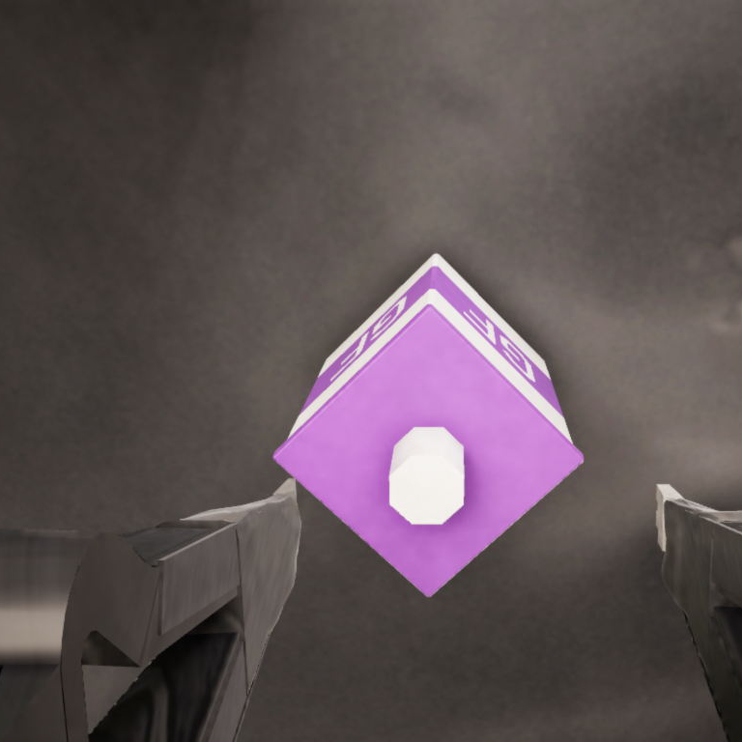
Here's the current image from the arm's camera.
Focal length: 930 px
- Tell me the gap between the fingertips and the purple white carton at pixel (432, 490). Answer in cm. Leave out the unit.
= 5
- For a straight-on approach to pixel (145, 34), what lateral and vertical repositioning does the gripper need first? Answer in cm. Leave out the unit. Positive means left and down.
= [9, -10]
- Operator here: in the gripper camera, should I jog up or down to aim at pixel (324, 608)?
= down
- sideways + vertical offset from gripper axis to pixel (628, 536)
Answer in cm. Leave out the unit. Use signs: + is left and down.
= [-5, 6]
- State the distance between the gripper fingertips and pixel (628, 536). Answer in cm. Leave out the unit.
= 17
